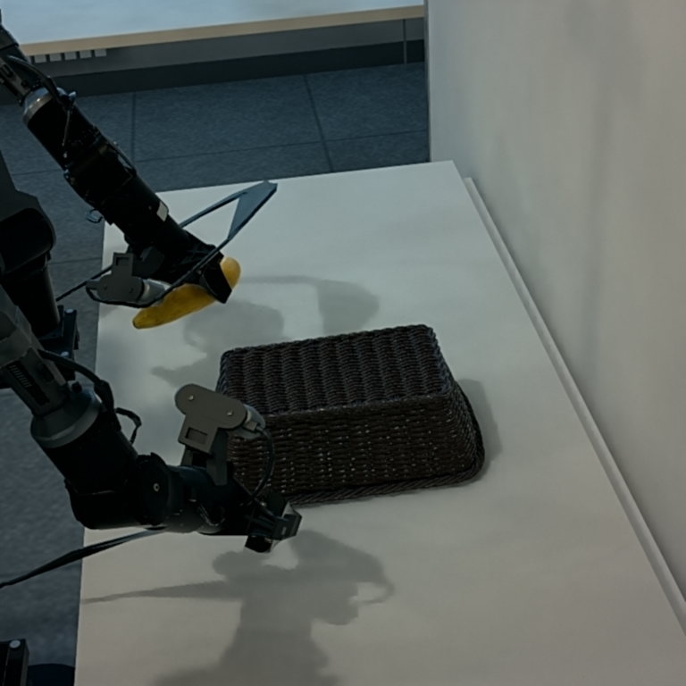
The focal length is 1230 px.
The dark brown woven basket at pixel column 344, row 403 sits 1.27 meters from the camera.
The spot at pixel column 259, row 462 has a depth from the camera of 1.27 meters.
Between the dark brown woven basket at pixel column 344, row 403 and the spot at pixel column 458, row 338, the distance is 0.30 meters.
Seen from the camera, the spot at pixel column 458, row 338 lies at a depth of 1.53 meters.
